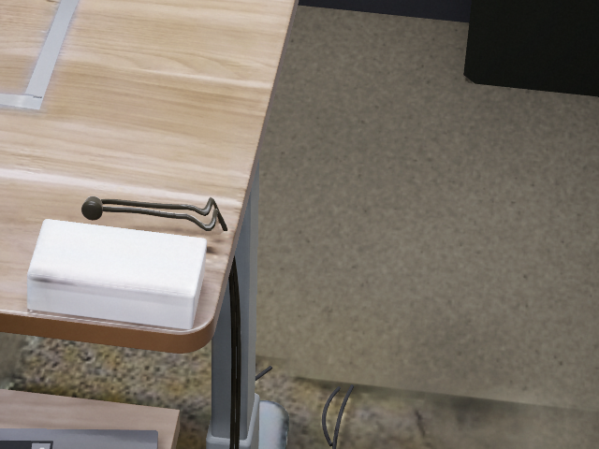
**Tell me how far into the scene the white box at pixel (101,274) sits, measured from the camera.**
1.78 meters

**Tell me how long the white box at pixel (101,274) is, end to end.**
0.14 meters

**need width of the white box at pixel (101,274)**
0.08 meters

